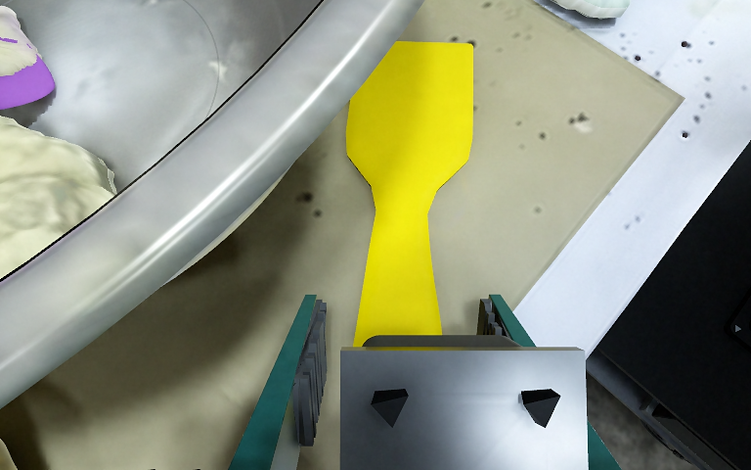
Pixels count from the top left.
Prompt: Which is the shorter reach from the fingertips, the point at 103,179 or the point at 473,193? Reply in plain English.
Response: Weighing the point at 103,179 against the point at 473,193, the one closer to the hand is the point at 473,193.

Prompt: Before approaching the point at 649,238, how far must I move horizontally and vertically to be lined up (centimetres)? A rough figure will do. Reply in plain English.
Response: To point right at the point at 649,238, I need to shift 11 centimeters right and 2 centimeters up.

Prompt: Forward distance along the gripper's pointing direction, fingertips to the point at 649,238 (centimetres)? A rough figure will do. Reply in plain English.
Response: Looking down the gripper's axis, the fingertips are behind the point at 649,238 by 4 centimeters.

